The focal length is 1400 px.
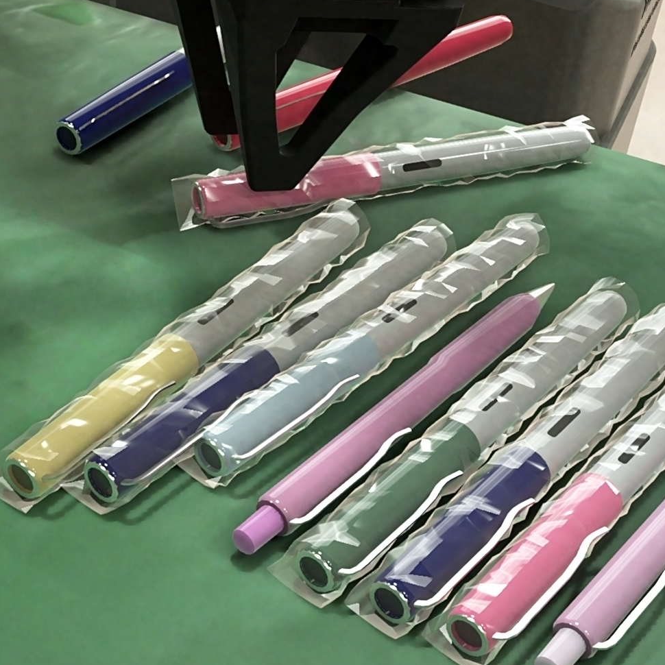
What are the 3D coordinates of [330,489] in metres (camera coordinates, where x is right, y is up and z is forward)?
(0.000, -0.037, 0.336)

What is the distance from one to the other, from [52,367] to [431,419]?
10.0 cm

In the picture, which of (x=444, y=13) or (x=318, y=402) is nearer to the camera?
(x=318, y=402)

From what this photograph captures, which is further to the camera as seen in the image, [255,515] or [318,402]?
[318,402]

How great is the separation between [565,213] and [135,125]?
0.143 metres

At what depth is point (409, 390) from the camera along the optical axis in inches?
14.20

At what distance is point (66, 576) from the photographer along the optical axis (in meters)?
0.317

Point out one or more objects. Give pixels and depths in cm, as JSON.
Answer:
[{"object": "lilac pen", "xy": [454, 373], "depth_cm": 37.0}]

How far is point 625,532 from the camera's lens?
34.6 centimetres

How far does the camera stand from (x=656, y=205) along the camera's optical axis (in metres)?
0.459

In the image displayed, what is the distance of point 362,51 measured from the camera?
39.7 centimetres

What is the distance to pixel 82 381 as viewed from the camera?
1.199 ft

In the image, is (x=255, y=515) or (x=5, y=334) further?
(x=5, y=334)

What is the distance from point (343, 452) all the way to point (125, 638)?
0.070 m

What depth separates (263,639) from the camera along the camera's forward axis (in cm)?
30.9

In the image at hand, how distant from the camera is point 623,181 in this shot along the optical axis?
467mm

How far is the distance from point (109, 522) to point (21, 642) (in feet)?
0.126

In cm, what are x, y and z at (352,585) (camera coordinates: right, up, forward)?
(0.5, -5.8, 32.4)
